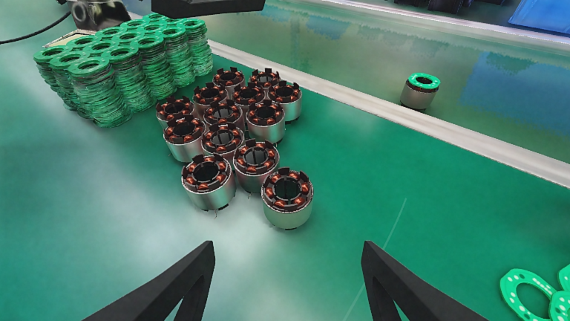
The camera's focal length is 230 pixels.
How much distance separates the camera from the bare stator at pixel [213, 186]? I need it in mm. The bare stator at pixel [213, 186] sits about 199 millimetres away.
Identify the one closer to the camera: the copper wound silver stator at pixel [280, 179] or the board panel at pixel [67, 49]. Looks like the copper wound silver stator.
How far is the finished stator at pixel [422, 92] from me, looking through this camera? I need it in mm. Roughly 330 millimetres from the viewpoint.
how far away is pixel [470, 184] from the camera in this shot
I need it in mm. Approximately 241 millimetres.
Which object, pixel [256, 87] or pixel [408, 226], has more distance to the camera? That would be pixel [256, 87].
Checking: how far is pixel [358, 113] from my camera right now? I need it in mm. I'd estimate 326 millimetres.
